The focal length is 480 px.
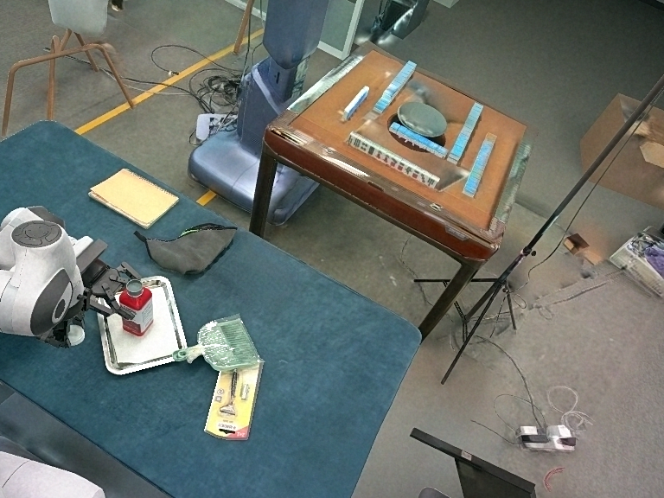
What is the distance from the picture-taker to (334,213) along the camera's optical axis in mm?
2707

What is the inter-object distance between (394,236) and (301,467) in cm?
174.7

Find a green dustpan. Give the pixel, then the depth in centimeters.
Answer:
(233, 335), 125.3 centimeters

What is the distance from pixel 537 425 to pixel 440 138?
4.487 feet

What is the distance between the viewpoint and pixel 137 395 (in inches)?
44.49

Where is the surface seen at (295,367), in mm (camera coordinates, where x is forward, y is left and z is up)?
(1268, 97, -311)

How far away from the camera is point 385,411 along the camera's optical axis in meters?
1.251

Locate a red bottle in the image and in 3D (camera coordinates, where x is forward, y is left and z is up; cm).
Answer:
[133, 303], at (110.3, 45.6, -12.6)

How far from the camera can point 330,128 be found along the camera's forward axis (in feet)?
6.427

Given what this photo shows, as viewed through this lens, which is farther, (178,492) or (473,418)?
(473,418)

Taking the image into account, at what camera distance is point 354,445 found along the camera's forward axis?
1.178m

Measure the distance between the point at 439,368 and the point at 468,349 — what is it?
8.07 inches

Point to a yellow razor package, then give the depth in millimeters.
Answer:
(239, 399), 1175 millimeters

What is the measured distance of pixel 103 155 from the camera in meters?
1.565

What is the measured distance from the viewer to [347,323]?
4.556 feet

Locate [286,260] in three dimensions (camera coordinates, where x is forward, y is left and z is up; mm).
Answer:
(1477, 140, -36)

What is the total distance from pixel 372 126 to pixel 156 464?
1501mm

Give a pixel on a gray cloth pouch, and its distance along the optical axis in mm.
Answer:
(181, 256), 1346 mm

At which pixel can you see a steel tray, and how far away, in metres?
(116,370), 1.139 metres

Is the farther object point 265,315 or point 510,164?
point 510,164

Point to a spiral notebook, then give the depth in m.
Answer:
[152, 201], 1.478 m

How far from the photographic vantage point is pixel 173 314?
4.144ft

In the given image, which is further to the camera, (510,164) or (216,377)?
(510,164)
